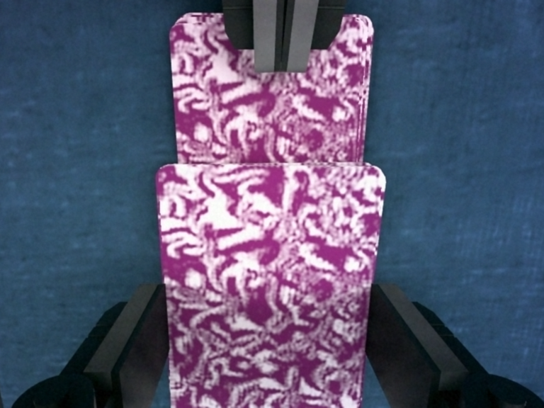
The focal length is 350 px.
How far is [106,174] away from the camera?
11.9cm

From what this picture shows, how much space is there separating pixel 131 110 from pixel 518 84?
0.125 m

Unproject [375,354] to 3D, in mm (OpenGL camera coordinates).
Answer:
(27, -40, -95)

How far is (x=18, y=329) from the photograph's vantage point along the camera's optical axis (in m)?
0.132

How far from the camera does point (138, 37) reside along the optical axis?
108 millimetres

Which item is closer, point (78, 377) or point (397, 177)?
point (78, 377)

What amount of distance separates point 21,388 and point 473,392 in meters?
0.163

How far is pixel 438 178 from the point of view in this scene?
12.5 cm

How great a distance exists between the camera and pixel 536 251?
0.134 meters

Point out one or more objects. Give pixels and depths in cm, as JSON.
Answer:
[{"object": "pink cards", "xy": [237, 303], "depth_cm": 9.9}]

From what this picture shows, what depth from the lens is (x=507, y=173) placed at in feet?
0.412

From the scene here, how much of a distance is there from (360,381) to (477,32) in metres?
0.112

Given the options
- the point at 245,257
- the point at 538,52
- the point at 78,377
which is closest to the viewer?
the point at 78,377

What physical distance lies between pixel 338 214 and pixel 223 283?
36 millimetres

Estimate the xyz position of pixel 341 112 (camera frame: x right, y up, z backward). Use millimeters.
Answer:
(21, 28, -111)

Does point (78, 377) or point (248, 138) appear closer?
point (78, 377)

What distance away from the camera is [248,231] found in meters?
0.094

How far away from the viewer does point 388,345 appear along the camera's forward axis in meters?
0.087
